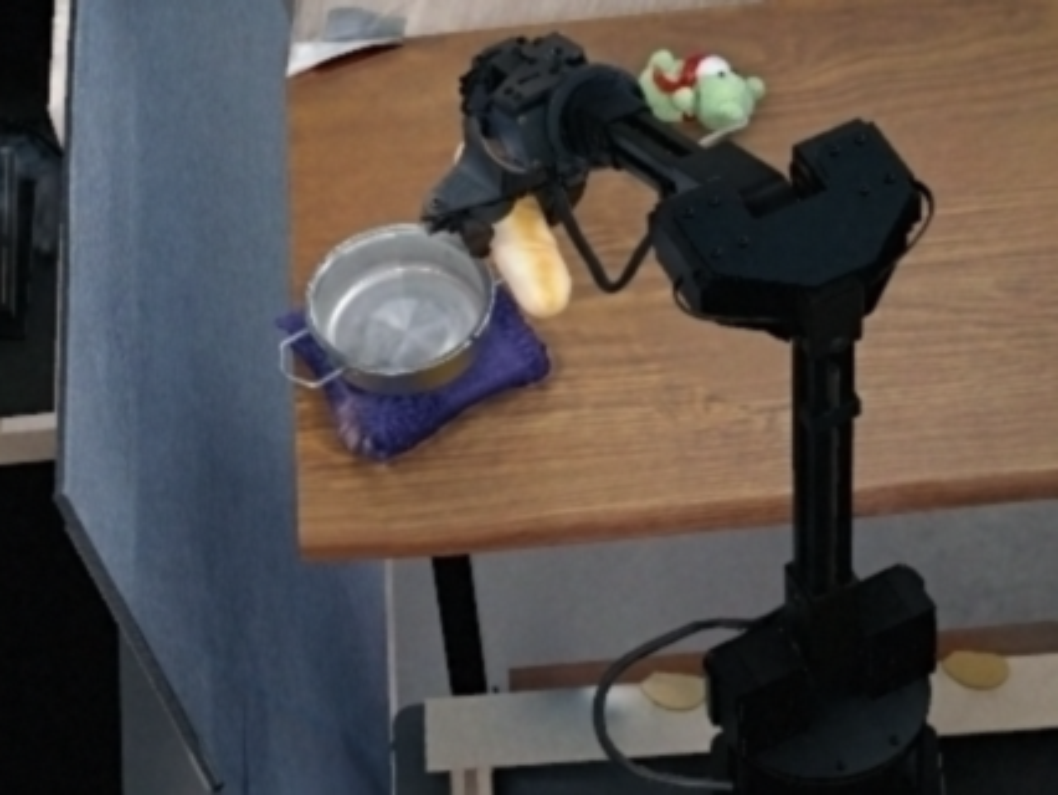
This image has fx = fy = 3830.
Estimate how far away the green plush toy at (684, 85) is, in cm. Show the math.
Physical span ≈ 6.3 cm
Edge pixels: (648, 64), (747, 122)
Apparent span = √((747 − 648)² + (122 − 64)²) = 115 px
Depth = focal length × physical span ÷ apparent span = 3830 × 6.3 ÷ 115 = 209.8 cm
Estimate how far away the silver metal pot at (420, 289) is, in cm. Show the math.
Physical span ≈ 9.8 cm
Edge pixels: (308, 285), (483, 343)
Apparent span = √((483 − 308)² + (343 − 285)²) = 184 px
Depth = focal length × physical span ÷ apparent span = 3830 × 9.8 ÷ 184 = 204.0 cm
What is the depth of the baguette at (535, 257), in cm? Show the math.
Physical span ≈ 3.0 cm
Edge pixels: (502, 273), (556, 248)
Apparent span = √((556 − 502)² + (273 − 248)²) = 60 px
Depth = focal length × physical span ÷ apparent span = 3830 × 3.0 ÷ 60 = 191.5 cm
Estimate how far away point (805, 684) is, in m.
1.723
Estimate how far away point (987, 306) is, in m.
2.015
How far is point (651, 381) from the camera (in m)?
2.008
